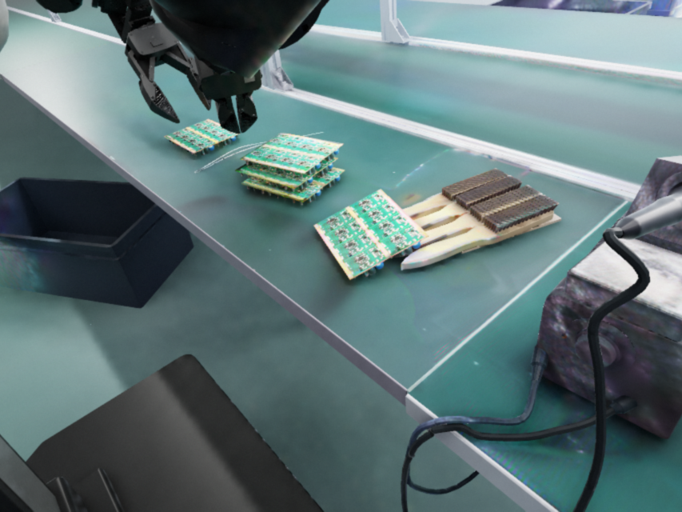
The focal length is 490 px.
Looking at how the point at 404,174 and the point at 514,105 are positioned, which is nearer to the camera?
the point at 404,174

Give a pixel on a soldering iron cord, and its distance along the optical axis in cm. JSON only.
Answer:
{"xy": [613, 304], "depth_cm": 25.9}

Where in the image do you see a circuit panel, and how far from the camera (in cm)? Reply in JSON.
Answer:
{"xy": [308, 154], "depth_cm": 70.6}

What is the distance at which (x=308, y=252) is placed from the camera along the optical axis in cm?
58.9

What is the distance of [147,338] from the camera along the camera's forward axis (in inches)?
61.45

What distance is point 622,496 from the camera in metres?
0.34

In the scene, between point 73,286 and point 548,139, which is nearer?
point 548,139

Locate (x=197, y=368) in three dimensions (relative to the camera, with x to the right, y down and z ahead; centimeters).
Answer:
(-31.4, 24.6, 105.3)

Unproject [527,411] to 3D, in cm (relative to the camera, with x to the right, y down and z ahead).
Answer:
(13.9, 11.6, 37.3)

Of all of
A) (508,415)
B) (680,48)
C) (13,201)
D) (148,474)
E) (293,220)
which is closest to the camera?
(508,415)

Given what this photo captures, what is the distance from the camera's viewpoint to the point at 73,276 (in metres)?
1.68

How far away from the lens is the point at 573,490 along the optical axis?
13.41 inches

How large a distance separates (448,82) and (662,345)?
790mm

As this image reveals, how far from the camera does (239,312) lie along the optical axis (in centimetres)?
161.5

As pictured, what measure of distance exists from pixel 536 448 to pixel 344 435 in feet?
2.99

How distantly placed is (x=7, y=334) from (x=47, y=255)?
0.31 meters

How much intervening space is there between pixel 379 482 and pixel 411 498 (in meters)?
0.08

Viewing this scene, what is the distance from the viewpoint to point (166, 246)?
1.78 metres

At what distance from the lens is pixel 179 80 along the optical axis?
1.25 meters
